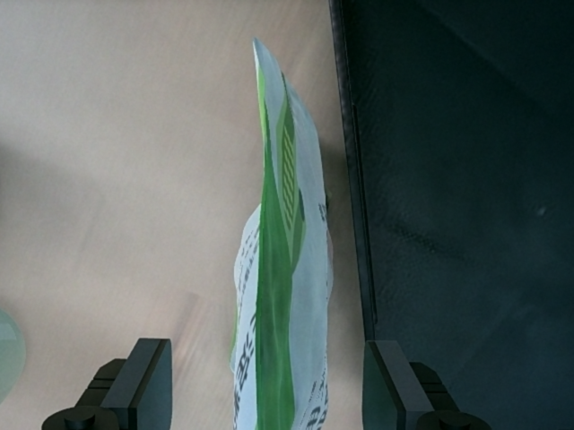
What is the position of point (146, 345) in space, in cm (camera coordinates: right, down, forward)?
(-3.1, 2.8, 14.5)

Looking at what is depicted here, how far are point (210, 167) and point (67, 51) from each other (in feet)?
0.277

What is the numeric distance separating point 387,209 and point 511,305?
82mm

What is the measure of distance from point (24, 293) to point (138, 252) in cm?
6.0

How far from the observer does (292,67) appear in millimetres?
316

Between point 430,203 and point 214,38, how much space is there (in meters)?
0.129

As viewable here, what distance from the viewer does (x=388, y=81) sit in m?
0.315

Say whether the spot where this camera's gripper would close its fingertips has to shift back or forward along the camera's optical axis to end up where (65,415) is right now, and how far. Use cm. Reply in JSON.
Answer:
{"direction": "back", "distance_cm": 4.3}

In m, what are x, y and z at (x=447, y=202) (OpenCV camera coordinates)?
(0.077, -0.006, 0.328)

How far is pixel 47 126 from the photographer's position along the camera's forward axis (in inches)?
12.33

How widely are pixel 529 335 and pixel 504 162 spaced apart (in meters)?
0.090

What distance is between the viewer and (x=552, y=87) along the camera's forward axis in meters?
0.321

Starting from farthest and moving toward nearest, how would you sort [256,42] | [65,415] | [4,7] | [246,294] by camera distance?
[4,7]
[246,294]
[256,42]
[65,415]

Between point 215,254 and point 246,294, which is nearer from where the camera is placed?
point 246,294

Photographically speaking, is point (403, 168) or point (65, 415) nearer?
point (65, 415)

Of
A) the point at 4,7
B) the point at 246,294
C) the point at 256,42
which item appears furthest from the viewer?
the point at 4,7

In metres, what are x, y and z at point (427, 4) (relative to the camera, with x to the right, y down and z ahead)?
(0.064, -0.096, 0.309)

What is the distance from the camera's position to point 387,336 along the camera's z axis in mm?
338

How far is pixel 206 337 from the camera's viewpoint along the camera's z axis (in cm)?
33.8

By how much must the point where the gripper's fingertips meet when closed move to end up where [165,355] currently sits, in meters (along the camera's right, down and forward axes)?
(-0.022, -0.008, -0.005)

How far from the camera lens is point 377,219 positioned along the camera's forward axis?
32.6 centimetres

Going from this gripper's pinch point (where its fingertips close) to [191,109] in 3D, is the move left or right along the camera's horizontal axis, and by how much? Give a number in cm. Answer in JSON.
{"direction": "left", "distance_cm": 4.1}

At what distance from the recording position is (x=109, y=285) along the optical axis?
32.9 centimetres

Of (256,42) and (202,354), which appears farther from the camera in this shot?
(202,354)

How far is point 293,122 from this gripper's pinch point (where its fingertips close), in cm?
9.4

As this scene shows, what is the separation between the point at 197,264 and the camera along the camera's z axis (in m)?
0.330

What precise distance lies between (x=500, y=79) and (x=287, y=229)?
0.599ft
